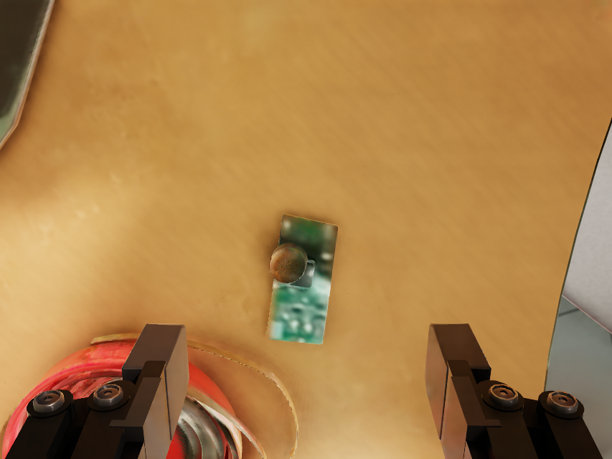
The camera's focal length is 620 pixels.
> If you stretched a string from point (584, 242) straight to the small green circuit board near (307, 280), how long would it be?
about 56.1 centimetres
> Find the depth of point (125, 347).
about 22.5 centimetres
> How far would I have to move to get from point (163, 409) to point (39, 10) in a straight line?
about 13.9 centimetres
> How much distance separates the camera from the small green circuit board near (307, 280)?
about 21.8 centimetres
> Estimate the real-world distance between point (168, 334) and point (125, 347).
about 10.3 centimetres
